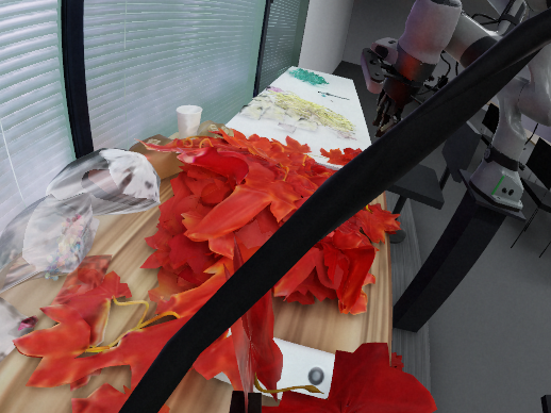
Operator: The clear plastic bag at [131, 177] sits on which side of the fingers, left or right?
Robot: left
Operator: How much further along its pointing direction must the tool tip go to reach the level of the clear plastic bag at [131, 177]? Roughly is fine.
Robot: approx. 31 centimetres
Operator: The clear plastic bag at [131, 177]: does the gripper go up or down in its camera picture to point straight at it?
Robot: up
